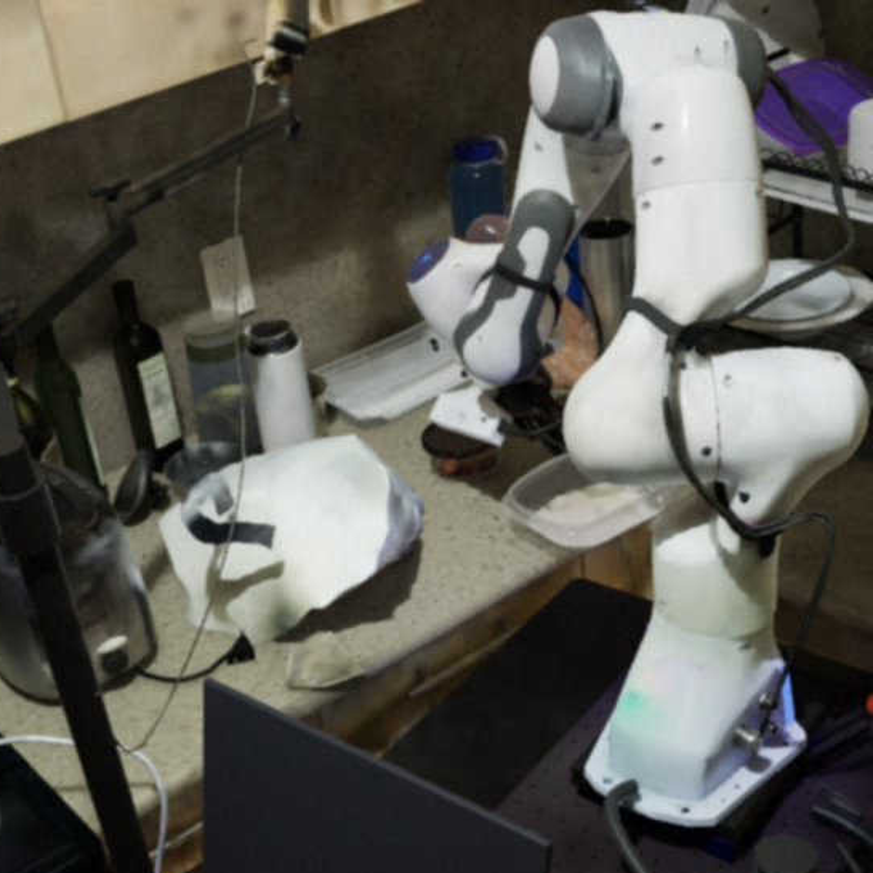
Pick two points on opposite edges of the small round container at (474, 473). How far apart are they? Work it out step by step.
Actual span: about 9.0 cm
Edge pixels: (434, 471), (501, 459)
Span in the image = sqrt((501 - 434)^2 + (471 - 459)^2) = 68 px
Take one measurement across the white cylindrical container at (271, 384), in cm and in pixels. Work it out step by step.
Actual span: about 7.3 cm
Edge pixels: (251, 389), (307, 378)
Span in the image = sqrt((307 - 251)^2 + (389 - 378)^2) = 57 px
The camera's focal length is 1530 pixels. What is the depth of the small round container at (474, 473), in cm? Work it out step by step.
Distance = focal length * actual span / span in the image = 1530 * 9.0 / 68 = 202.5 cm
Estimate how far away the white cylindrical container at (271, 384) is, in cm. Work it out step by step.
Distance = focal length * actual span / span in the image = 1530 * 7.3 / 57 = 195.9 cm
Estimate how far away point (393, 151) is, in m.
2.257
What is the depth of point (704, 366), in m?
1.293
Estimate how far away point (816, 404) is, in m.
1.262
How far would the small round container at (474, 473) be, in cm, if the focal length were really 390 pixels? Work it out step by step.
Distance = focal length * actual span / span in the image = 390 * 9.0 / 68 = 51.6 cm
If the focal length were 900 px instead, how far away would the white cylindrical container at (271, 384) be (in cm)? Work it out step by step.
Distance = focal length * actual span / span in the image = 900 * 7.3 / 57 = 115.3 cm
